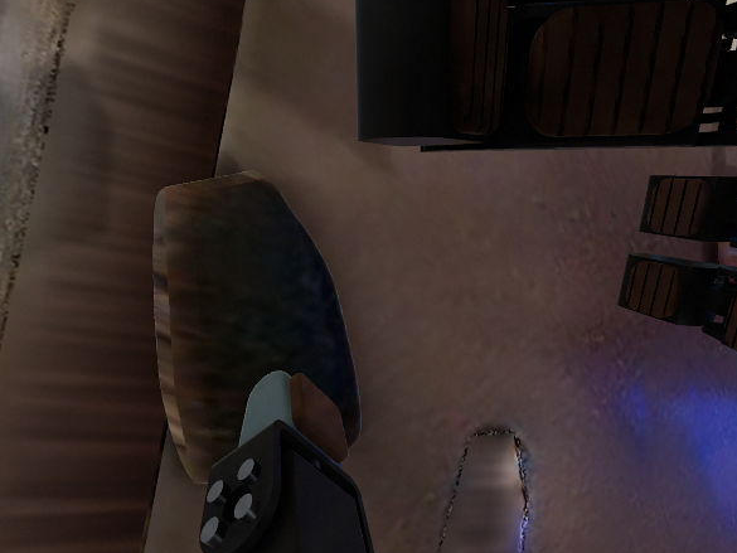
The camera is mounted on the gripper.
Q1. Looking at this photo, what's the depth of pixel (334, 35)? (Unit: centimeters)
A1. 19.5

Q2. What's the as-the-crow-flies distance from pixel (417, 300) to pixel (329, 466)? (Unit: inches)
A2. 5.3

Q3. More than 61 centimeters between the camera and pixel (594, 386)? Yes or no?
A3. No

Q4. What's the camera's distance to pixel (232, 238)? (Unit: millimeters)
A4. 150

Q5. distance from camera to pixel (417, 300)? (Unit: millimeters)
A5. 214

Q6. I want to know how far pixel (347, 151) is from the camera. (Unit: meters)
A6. 0.198

